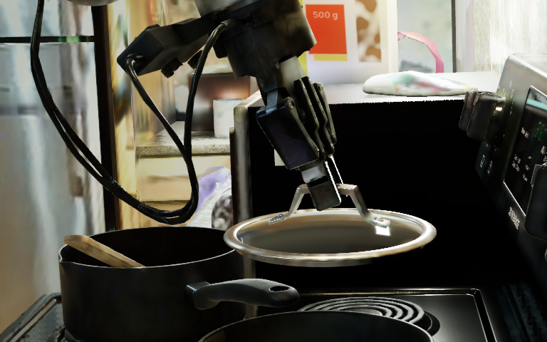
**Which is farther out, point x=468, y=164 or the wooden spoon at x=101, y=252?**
Point x=468, y=164

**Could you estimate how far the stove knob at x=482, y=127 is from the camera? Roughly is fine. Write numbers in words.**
Forty-eight inches

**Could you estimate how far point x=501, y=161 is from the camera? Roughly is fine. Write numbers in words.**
Forty-six inches

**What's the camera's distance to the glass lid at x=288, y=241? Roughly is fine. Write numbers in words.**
Thirty-five inches

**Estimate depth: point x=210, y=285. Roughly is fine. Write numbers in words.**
Forty-four inches

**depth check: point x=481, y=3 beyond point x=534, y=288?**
Yep

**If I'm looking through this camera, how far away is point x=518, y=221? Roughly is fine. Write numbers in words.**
Thirty-eight inches

